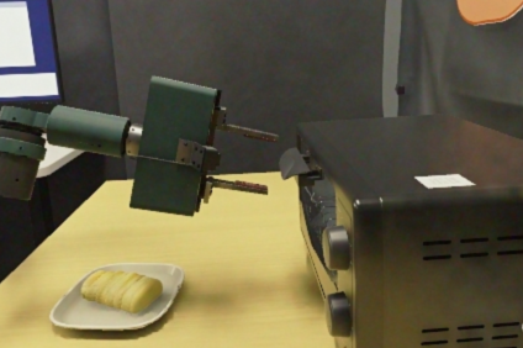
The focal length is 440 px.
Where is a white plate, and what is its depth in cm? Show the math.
Pixel: (86, 319)
Endpoints: (63, 296), (174, 296)
Size in the image = 174 − 63 = 111 px
Physical size ≈ 14.4 cm
Distance from the camera = focal length × physical size / size in the image = 440 × 14.4 / 111 = 57.1 cm
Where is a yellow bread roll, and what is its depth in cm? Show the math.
Pixel: (119, 290)
Endpoints: (117, 308), (126, 272)
Size in the image = √((126 − 117)² + (308 − 272)²) = 37 px
Physical size ≈ 4.4 cm
Distance from the camera = focal length × physical size / size in the image = 440 × 4.4 / 37 = 52.3 cm
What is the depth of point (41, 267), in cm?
66.5
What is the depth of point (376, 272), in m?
0.343
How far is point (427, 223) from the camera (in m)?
0.340
